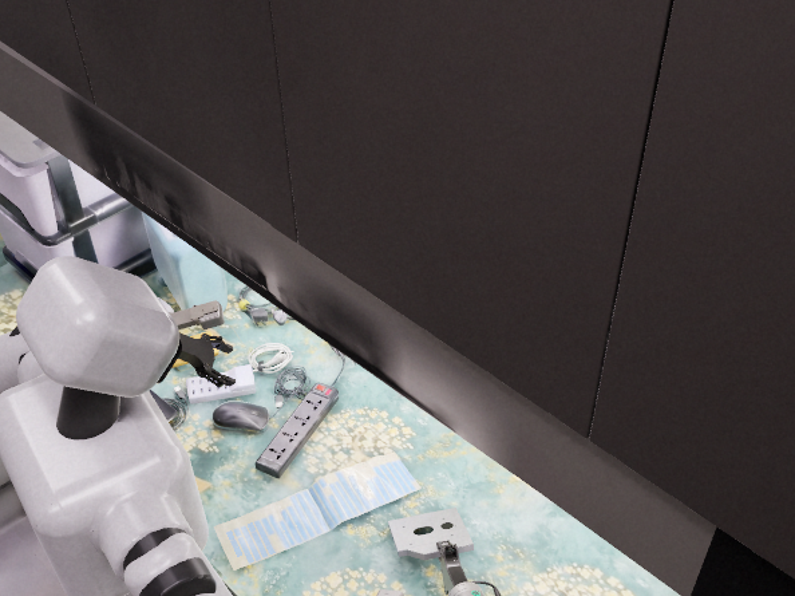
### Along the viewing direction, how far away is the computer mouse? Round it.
1.9 m

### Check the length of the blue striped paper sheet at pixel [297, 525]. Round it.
0.4 m

